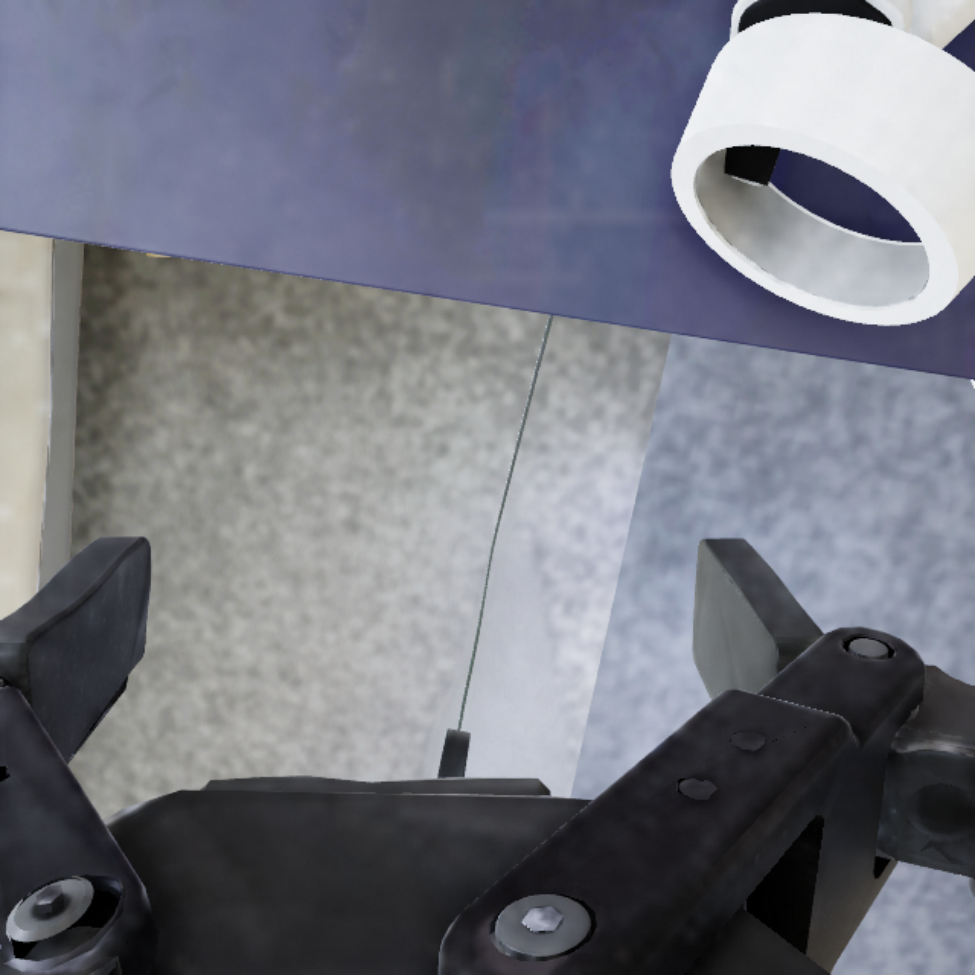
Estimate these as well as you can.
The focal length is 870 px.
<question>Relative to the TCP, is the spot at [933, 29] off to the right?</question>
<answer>Yes.</answer>
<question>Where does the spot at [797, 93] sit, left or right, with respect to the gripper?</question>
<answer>Pretty sure it's right.</answer>
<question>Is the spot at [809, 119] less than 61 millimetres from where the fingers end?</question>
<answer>No.</answer>
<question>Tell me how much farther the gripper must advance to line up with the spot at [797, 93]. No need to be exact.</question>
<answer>About 0.08 metres, forward only.</answer>
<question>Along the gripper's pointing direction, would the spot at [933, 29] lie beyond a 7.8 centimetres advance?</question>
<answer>Yes.</answer>
